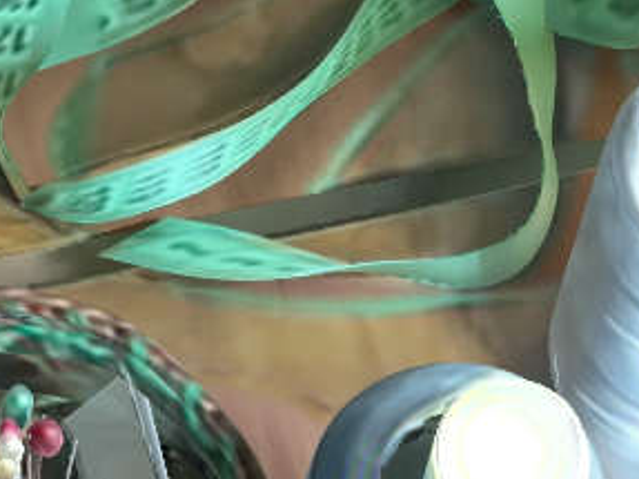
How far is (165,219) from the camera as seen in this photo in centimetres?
116.7

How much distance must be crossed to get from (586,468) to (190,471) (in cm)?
11.8

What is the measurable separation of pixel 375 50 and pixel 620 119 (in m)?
0.120

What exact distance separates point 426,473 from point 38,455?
0.089 meters

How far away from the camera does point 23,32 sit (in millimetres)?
1180

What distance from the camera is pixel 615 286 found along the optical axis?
108.3 centimetres

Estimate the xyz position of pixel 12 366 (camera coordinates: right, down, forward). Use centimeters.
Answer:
(-5.8, 2.4, 114.3)

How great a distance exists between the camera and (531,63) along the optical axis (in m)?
1.169

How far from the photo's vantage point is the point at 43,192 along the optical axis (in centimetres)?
116.7

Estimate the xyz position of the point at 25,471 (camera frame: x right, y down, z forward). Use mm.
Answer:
(-55, 43, 1126)

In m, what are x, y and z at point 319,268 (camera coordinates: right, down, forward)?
(0.000, 0.006, 1.158)

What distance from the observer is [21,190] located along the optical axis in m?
1.166

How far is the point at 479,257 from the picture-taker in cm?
115.1

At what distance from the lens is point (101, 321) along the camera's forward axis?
3.649 feet

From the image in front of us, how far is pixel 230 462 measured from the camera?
3.612 feet

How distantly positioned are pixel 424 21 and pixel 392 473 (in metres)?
0.152
